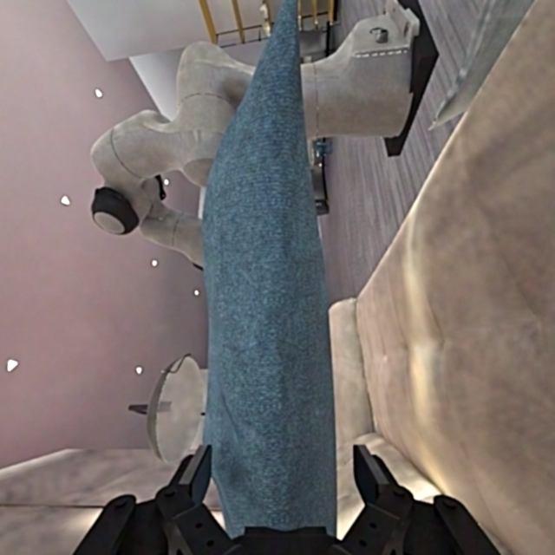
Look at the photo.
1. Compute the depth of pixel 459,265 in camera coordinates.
The camera is 372 millimetres from pixel 459,265.
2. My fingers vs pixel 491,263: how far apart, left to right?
For pixel 491,263: 252 millimetres to the right.
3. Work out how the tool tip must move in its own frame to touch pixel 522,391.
Looks like 255 millimetres to the right, 0 millimetres up and 113 millimetres forward.
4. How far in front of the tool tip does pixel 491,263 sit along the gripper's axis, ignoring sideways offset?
138 millimetres forward.
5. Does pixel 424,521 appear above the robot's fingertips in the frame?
No.
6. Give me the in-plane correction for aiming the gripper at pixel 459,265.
That's 254 millimetres to the right and 145 millimetres up.
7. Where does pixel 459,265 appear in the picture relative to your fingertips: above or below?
In the picture, pixel 459,265 is above the fingertips.
